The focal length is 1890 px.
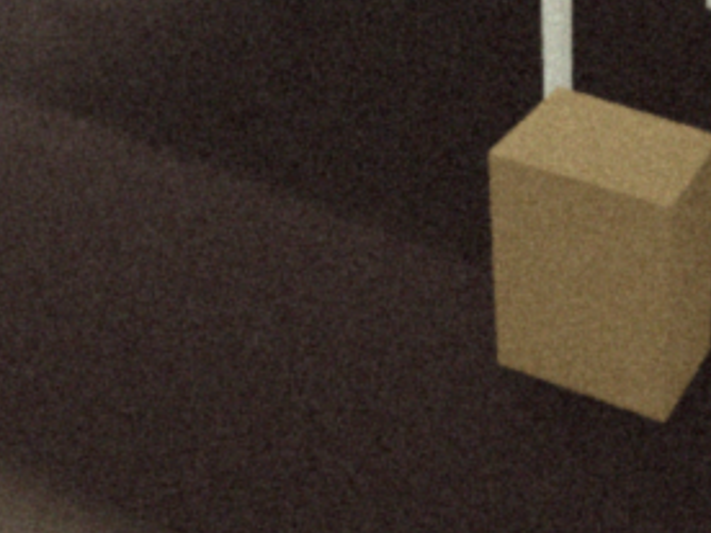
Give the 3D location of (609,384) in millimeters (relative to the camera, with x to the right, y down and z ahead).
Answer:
(383, 178, 2823)

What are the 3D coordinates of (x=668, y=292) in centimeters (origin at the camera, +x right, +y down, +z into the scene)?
(44.3, 3.6, 264.7)

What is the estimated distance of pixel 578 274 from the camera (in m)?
2.73

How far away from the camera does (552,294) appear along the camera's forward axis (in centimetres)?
278.2

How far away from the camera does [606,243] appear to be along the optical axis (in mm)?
2661

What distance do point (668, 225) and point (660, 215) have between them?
18 mm

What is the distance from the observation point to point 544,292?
2788mm

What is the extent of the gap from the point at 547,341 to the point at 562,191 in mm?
291

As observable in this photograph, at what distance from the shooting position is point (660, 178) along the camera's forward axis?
2.61 m

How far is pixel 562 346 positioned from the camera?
2832mm

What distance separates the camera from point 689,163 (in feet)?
8.64

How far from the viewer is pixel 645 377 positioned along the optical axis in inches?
109.03

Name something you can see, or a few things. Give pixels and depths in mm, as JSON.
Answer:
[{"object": "carton", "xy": [583, 245], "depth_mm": 2690}]
